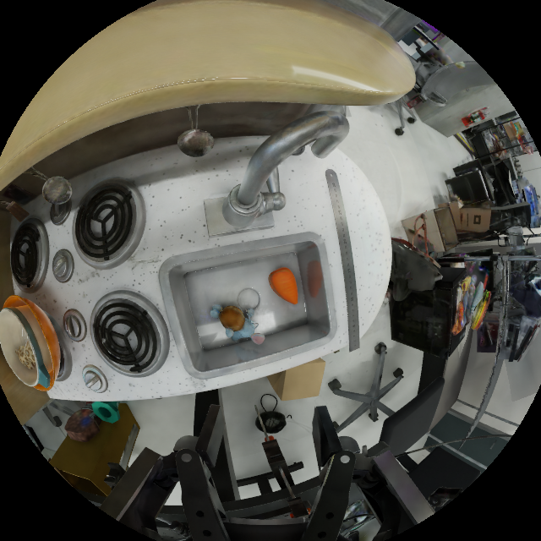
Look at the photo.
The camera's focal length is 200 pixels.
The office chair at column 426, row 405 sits 23.5 inches from the camera.
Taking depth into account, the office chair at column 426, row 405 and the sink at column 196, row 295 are 42.5 inches apart.
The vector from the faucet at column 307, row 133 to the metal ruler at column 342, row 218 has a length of 9.5 inches.
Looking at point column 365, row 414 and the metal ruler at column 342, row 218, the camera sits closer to the metal ruler at column 342, row 218.
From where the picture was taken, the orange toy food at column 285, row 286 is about 13.6 inches away.
